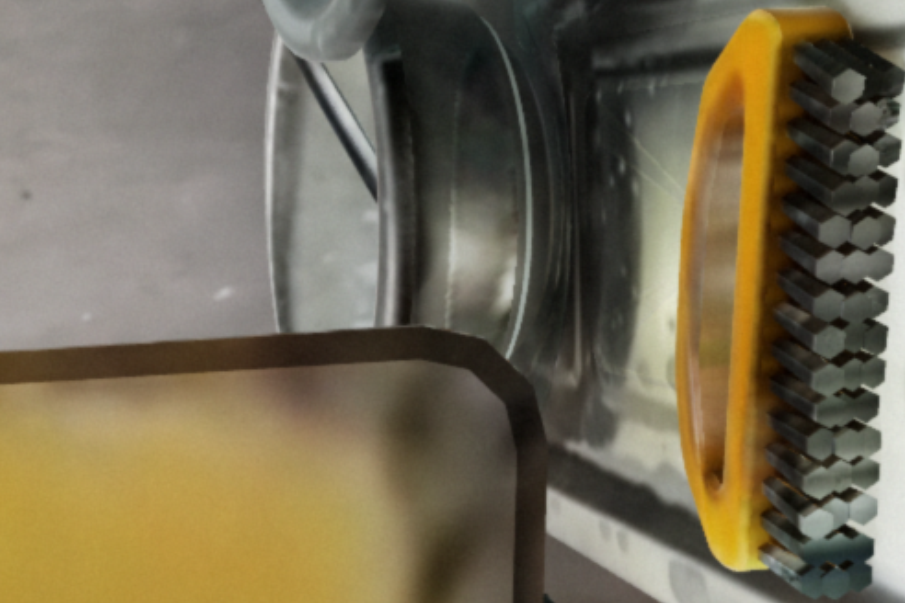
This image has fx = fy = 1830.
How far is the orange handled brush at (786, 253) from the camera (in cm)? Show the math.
Physical size ≈ 11.4 cm
Edges: (765, 567), (803, 7)
Size in pixels = √((803 − 765)² + (567 − 7)²) = 561 px
Depth = focal length × physical size ÷ size in pixels = 1830 × 11.4 ÷ 561 = 37.2 cm
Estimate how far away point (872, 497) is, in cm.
36.3
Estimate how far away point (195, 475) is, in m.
0.086
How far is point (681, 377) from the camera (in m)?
0.411
